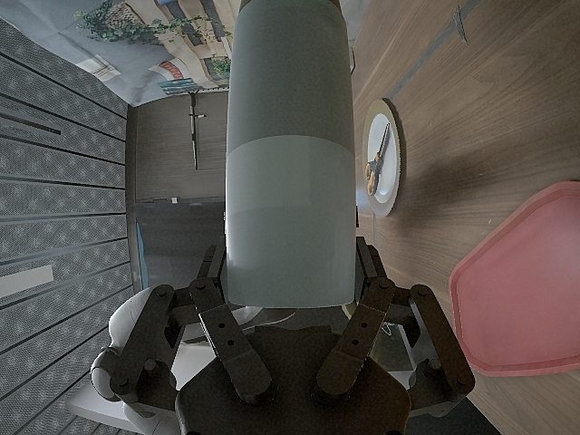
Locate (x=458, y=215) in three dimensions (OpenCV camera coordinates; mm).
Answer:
(214, -3, 321)

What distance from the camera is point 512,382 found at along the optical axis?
190 mm

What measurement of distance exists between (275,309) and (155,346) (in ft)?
1.215

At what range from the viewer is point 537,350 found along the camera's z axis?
164 mm

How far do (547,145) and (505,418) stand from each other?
269mm

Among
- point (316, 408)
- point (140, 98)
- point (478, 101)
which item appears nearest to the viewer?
point (316, 408)

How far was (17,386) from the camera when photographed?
74.5 centimetres

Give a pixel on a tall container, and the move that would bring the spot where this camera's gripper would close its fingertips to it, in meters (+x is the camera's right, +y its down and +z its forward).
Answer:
[306, 219], offset (0.006, -0.017, -0.045)

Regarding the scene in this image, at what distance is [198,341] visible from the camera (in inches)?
19.03

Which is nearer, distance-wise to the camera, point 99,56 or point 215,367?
point 215,367

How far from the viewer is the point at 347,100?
0.507ft

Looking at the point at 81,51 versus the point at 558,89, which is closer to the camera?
the point at 558,89

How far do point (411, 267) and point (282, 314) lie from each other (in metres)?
0.241

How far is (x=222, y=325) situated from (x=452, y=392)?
0.299ft

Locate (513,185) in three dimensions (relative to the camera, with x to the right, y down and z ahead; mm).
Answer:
(213, -31, 214)

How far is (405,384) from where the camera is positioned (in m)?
1.357

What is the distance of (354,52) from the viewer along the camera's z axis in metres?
0.730

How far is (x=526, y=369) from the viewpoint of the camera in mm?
169

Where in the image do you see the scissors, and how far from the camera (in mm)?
(373,167), 622 mm
